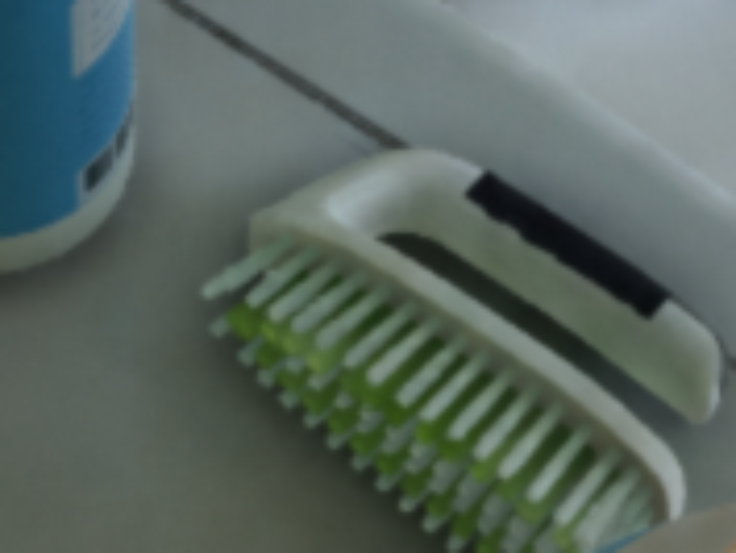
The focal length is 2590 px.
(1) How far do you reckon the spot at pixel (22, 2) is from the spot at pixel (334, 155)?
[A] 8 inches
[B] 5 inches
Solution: B
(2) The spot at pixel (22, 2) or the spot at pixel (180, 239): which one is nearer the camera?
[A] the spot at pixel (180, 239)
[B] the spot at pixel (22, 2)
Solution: B
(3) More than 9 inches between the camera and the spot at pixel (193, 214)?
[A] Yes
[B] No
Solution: A
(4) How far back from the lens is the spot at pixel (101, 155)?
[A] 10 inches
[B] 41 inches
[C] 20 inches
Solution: C
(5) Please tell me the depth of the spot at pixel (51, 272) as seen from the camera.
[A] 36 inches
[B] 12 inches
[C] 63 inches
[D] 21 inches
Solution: D
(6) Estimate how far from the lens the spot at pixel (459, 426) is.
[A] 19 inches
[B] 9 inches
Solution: A
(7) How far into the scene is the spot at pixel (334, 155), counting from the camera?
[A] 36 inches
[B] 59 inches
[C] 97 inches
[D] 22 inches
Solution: D
